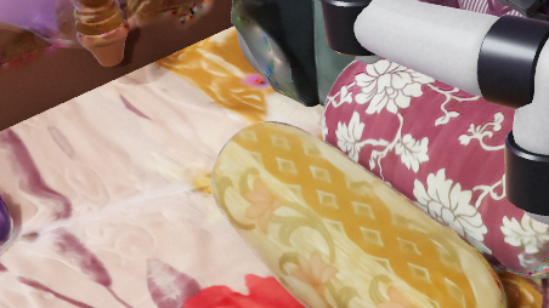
the spot at pixel (29, 176) to the spot at pixel (541, 252) depth separation = 0.3 m
measured depth of the gold patterned bolster pillow seen at (293, 210) = 1.9 m
which nearer the spot at pixel (146, 103) vs the spot at pixel (51, 301) = the spot at pixel (51, 301)
